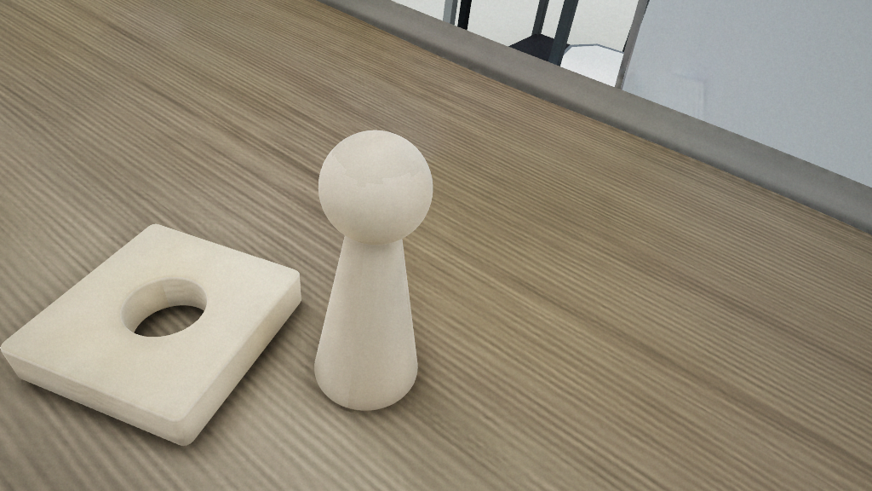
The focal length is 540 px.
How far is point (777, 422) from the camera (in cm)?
13.2
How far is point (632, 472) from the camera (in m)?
0.117
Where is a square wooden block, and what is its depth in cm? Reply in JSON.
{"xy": [220, 347], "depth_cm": 11.6}
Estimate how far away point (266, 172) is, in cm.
18.3
